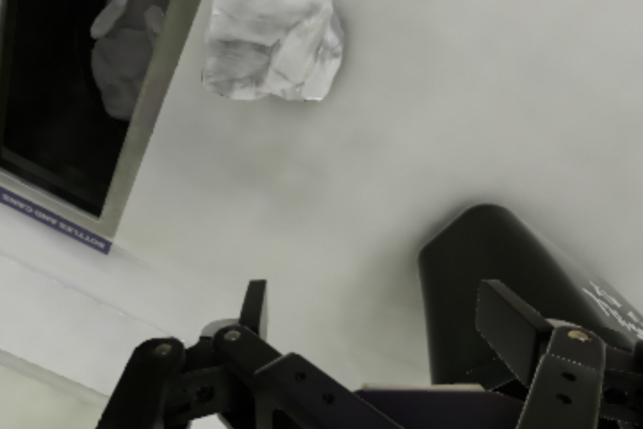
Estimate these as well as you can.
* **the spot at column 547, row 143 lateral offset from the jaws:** 16.8 centimeters to the right
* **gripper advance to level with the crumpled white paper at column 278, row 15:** 8.0 centimeters
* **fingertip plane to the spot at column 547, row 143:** 15.0 centimeters
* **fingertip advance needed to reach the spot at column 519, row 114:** 14.7 centimeters
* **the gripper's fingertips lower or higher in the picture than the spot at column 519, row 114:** lower
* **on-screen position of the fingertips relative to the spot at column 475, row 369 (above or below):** above
